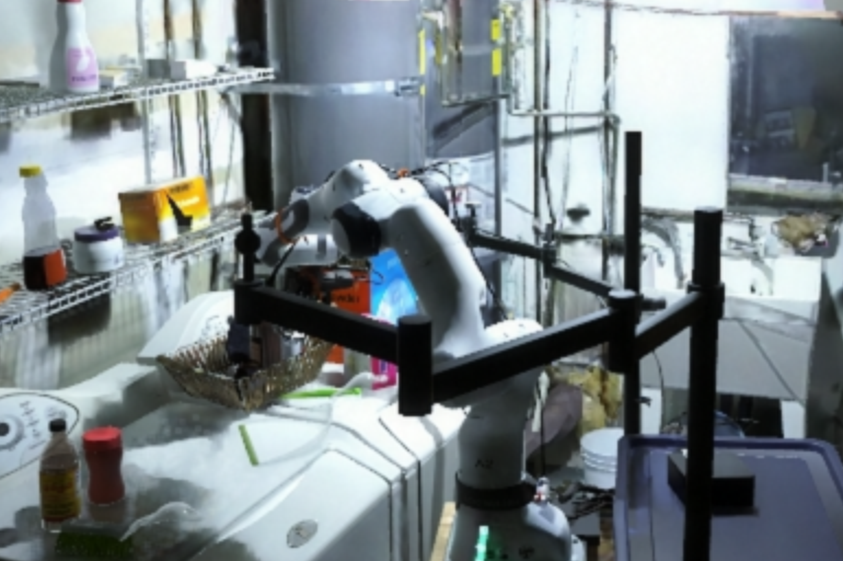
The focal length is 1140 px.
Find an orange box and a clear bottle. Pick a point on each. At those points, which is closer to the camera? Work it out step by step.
Orange box: at (171, 196), depth ≈ 261.6 cm
Clear bottle: at (60, 478), depth ≈ 188.7 cm
Comparison: 188.7 < 261.6
Closer to the camera: clear bottle
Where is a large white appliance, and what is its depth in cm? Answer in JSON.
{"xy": [327, 559], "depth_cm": 204.2}
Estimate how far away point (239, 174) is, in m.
3.426
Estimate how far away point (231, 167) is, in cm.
337.7
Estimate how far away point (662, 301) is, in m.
2.140
